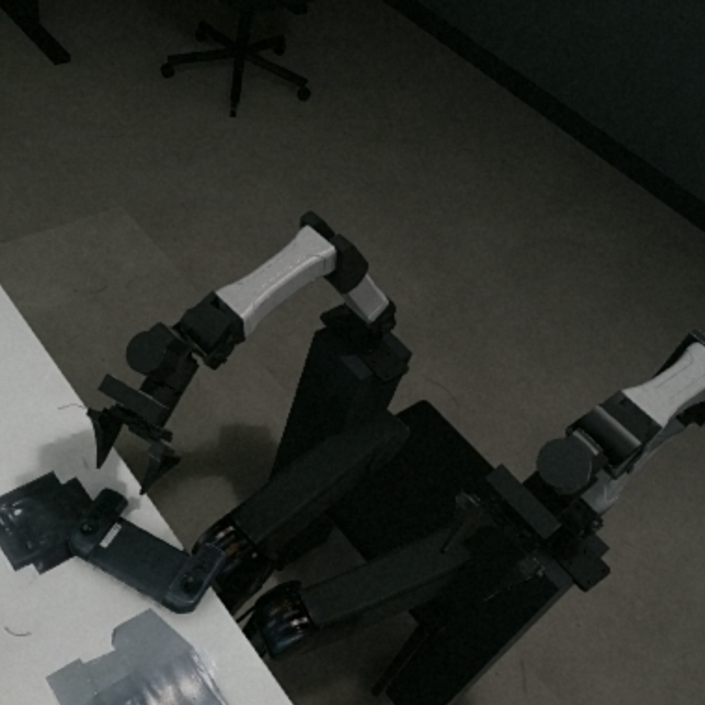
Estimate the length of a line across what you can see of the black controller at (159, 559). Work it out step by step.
Physical span ≈ 22.2 cm
Edge pixels: (82, 514), (208, 587)
Span in the image = √((208 - 82)² + (587 - 514)²) = 146 px
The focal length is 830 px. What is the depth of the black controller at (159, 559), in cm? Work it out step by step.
Depth = focal length · physical span / span in the image = 830 · 22.2 / 146 = 126.2 cm
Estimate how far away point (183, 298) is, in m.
2.684
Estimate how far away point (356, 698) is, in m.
1.934
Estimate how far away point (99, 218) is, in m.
2.866
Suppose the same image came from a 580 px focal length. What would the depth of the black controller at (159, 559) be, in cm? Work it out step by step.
Depth = focal length · physical span / span in the image = 580 · 22.2 / 146 = 88.2 cm
